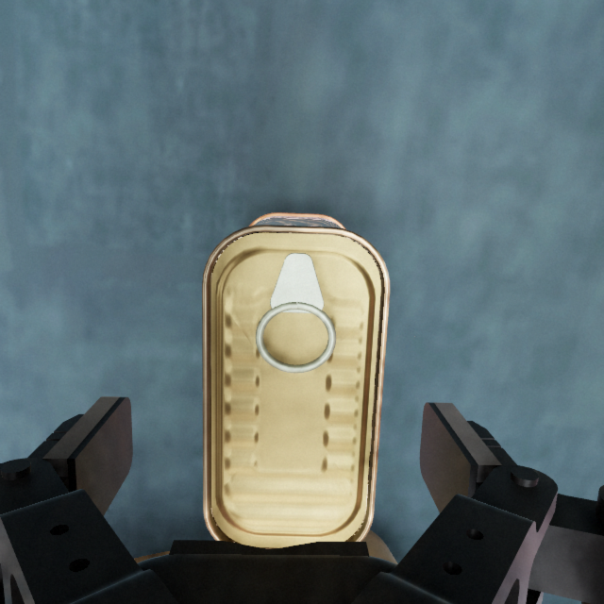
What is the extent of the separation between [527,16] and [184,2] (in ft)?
0.44

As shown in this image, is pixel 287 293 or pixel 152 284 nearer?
pixel 287 293

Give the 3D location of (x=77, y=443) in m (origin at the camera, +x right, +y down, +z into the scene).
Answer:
(-0.048, 0.031, 0.112)

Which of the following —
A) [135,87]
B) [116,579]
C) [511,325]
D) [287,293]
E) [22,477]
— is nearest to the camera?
[116,579]

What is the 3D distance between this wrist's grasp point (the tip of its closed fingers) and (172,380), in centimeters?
9.8

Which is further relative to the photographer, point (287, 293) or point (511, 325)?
point (511, 325)

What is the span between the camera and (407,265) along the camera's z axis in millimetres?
223

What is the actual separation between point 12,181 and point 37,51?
0.05 m

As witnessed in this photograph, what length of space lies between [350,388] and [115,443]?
6.2cm

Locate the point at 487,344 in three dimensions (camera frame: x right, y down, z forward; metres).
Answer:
(0.083, 0.019, 0.231)

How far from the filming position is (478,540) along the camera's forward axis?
2.92 inches

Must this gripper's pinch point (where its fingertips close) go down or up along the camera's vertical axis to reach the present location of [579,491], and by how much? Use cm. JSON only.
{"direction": "down", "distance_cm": 5.4}

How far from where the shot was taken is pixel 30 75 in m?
0.21

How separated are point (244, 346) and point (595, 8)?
7.60 inches

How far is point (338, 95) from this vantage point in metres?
0.21

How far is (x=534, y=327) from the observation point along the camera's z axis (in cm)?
22.9

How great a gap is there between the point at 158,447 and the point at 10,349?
3.08 inches

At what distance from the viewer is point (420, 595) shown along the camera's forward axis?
6.0cm

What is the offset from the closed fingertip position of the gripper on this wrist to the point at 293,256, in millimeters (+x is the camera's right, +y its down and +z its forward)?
(5, -47, -18)

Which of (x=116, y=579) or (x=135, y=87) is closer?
(x=116, y=579)

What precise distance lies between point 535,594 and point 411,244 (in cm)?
14.7

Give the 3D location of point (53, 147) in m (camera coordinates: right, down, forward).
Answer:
(-0.102, -0.063, 0.212)

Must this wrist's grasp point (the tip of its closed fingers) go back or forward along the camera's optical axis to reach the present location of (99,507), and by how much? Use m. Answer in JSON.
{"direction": "back", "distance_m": 0.029}

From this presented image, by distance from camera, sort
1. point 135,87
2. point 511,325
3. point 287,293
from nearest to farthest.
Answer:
1. point 287,293
2. point 135,87
3. point 511,325

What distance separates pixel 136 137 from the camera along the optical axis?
0.693ft

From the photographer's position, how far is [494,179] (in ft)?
0.71

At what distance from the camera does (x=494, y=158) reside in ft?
0.70
